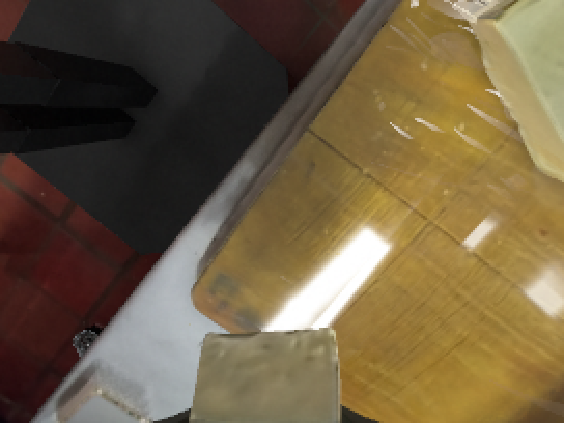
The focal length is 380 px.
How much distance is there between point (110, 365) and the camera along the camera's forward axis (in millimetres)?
382

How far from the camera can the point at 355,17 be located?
0.281 metres

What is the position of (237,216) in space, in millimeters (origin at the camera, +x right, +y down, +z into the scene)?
(-40, 5, 329)

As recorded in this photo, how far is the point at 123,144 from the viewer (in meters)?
0.930

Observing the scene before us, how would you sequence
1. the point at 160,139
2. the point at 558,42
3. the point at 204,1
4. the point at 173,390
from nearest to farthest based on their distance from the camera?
the point at 558,42
the point at 173,390
the point at 204,1
the point at 160,139

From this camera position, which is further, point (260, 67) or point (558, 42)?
point (260, 67)

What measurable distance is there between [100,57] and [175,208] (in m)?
0.389

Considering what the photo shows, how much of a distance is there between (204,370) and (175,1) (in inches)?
34.60

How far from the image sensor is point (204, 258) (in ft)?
1.122

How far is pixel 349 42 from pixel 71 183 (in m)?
0.907

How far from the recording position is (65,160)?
95.5 cm

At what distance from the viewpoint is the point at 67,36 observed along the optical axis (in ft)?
2.872

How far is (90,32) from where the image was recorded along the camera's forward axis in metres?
0.868

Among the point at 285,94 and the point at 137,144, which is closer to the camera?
the point at 285,94

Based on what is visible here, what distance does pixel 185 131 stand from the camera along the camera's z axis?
909 millimetres

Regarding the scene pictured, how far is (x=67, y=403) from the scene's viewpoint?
400 mm

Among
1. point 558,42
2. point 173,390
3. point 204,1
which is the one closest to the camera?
point 558,42

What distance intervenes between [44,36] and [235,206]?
85.3 centimetres

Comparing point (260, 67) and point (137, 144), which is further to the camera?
point (137, 144)

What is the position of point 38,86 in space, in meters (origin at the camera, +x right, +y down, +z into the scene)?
(-0.338, -0.173, 0.525)

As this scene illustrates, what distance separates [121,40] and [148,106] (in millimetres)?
154

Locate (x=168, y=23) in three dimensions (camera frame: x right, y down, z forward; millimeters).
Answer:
(-255, -419, 848)

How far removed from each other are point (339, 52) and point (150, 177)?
0.759 metres
